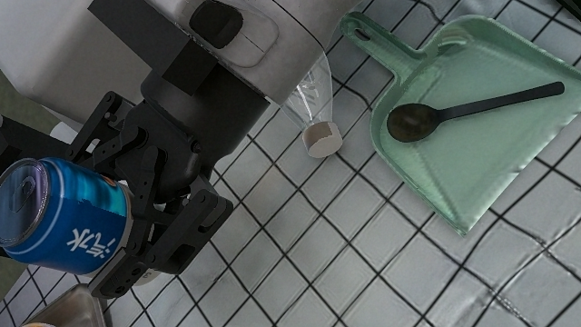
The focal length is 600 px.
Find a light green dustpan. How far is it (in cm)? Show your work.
Location: (487, 162)
Edge pixels: (378, 154), (500, 23)
Span in the image = √((500 − 378)² + (154 − 23)²) = 179 px
Real span ≈ 14.1 cm
Distance = focal length × real span / span in the image = 600 × 14.1 / 179 = 47.3 cm
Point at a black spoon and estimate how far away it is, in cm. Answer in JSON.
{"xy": [427, 119], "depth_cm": 49.9}
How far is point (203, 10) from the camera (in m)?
0.320
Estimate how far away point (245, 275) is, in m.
0.544
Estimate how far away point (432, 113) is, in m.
0.495
